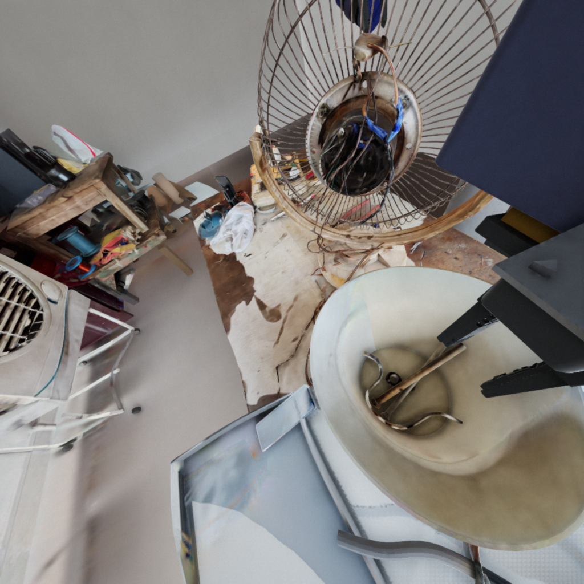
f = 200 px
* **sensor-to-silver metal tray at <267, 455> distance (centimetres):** 18.5
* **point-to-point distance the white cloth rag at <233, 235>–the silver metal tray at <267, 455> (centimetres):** 64.4
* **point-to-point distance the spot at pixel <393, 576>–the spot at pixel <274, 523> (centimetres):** 8.8
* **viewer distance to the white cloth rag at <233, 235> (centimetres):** 69.7
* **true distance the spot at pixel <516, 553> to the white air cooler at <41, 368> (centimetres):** 145.4
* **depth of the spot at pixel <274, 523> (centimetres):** 16.3
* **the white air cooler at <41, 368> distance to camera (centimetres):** 87.3
